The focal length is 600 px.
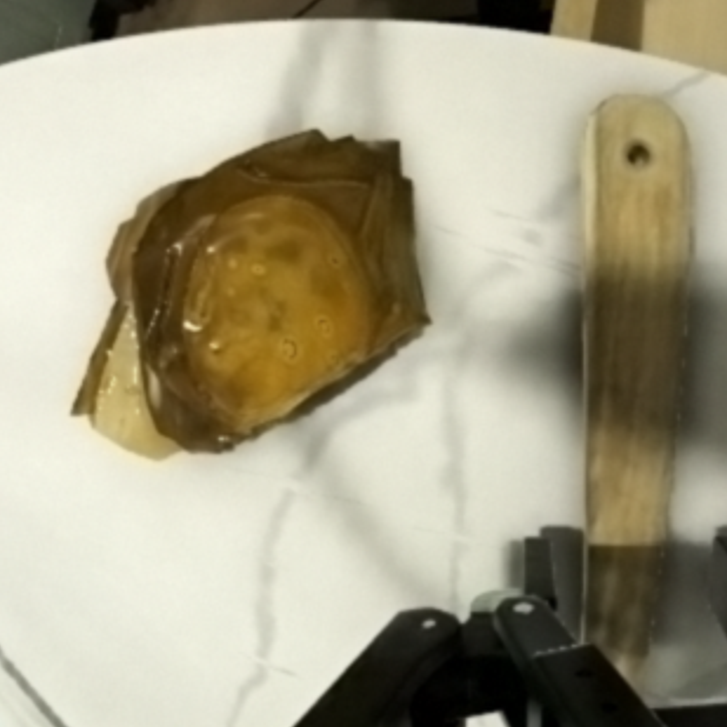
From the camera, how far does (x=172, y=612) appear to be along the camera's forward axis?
0.197 metres

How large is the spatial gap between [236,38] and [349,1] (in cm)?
109.2

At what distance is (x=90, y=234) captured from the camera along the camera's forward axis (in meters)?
0.191

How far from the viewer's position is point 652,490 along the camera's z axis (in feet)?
0.472

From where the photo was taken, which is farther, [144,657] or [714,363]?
[144,657]

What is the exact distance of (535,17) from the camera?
2.612 ft

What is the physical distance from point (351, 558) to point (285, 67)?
15.0cm

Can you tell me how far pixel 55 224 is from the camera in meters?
0.195

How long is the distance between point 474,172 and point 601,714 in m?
0.136

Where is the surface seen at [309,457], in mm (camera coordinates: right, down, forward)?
(-16, 27, 177)

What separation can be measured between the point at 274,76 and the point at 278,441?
0.361ft

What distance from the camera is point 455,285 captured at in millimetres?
163

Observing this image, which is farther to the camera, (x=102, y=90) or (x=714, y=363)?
(x=102, y=90)

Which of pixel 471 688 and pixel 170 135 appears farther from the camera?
pixel 170 135

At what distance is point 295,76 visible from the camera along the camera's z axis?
169 millimetres

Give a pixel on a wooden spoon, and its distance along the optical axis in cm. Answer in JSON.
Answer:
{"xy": [617, 589], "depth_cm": 14.8}

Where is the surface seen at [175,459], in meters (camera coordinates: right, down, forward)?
(-0.062, 0.029, 0.189)

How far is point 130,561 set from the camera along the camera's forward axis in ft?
0.652
